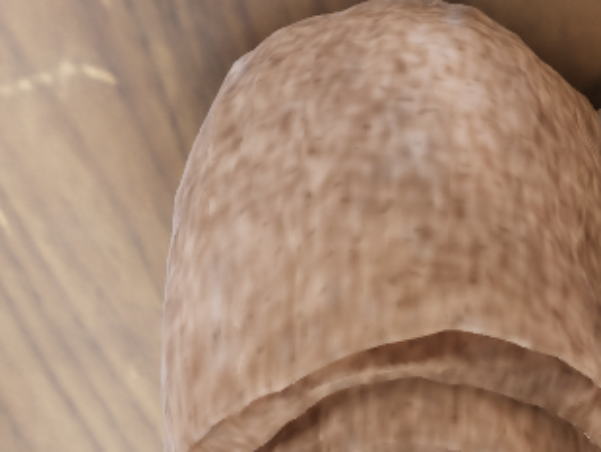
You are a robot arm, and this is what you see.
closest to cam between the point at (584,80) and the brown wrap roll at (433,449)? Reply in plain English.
Of the point at (584,80) and the brown wrap roll at (433,449), the camera is closer to the brown wrap roll at (433,449).
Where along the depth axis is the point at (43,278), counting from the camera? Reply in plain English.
Seen from the camera, the point at (43,278) lies at a depth of 205 mm.
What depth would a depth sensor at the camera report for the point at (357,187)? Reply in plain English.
In camera coordinates, the point at (357,187) has a depth of 120 mm.
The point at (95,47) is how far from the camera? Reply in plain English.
The point at (95,47) has a depth from the camera of 174 mm.
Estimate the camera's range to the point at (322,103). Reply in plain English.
The point at (322,103) sits 132 mm from the camera.
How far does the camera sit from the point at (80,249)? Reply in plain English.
The estimated depth of the point at (80,249) from the camera is 200 mm.
